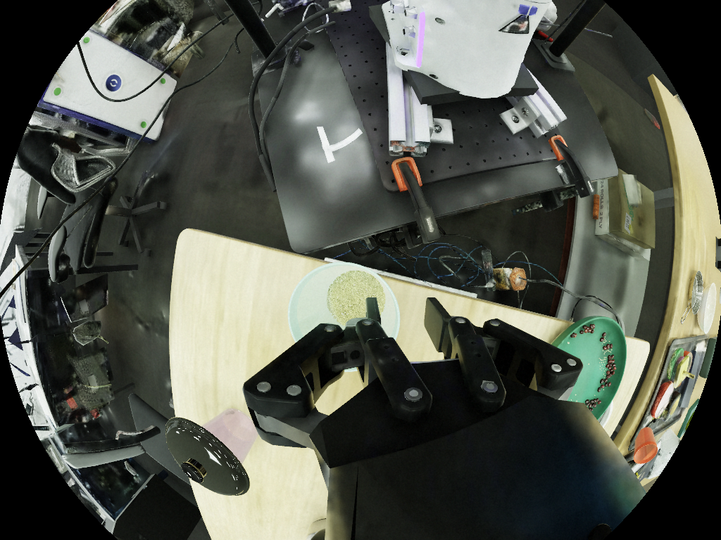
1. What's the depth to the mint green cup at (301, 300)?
Approximately 18.2 centimeters.
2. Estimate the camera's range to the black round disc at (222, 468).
Approximately 16.9 centimeters.
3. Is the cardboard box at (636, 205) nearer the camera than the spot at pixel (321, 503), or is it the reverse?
The spot at pixel (321, 503).
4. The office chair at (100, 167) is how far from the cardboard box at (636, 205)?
Approximately 249.9 centimeters.
